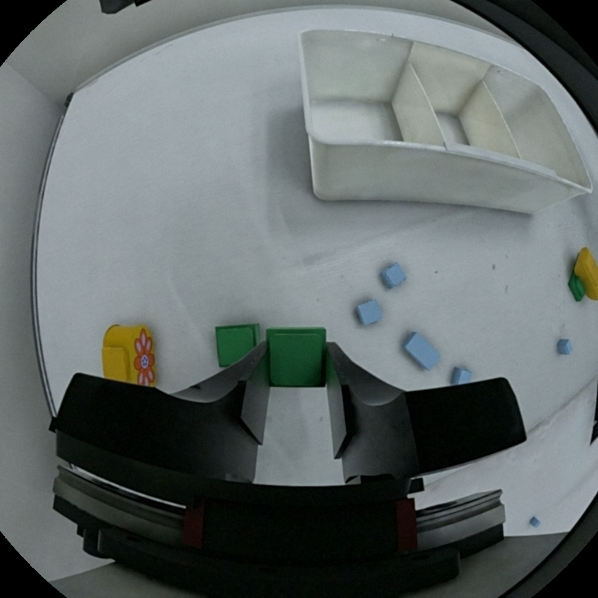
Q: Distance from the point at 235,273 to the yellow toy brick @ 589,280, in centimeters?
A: about 41 centimeters
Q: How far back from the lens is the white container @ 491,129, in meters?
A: about 0.17 meters
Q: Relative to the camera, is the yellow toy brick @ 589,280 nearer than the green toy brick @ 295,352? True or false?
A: false
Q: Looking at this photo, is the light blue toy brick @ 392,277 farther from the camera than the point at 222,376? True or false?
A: true
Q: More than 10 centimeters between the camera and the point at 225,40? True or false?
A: true
